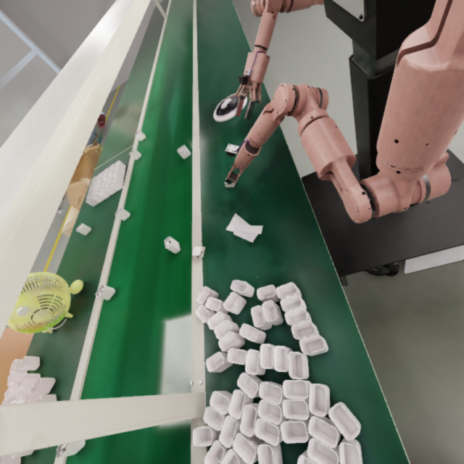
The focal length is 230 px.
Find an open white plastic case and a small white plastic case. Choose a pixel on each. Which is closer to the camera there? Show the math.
Open white plastic case: at (293, 358), depth: about 46.5 cm
Small white plastic case: at (232, 302), depth: about 58.3 cm
Compare the depths: 46.5 < 58.3
Closer: open white plastic case
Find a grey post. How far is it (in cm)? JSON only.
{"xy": [68, 419], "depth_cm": 28.8}
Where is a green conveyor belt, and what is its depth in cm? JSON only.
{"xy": [158, 299], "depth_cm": 73.8}
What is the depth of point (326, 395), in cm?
39.0
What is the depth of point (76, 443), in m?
0.599
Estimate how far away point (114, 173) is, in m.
1.266
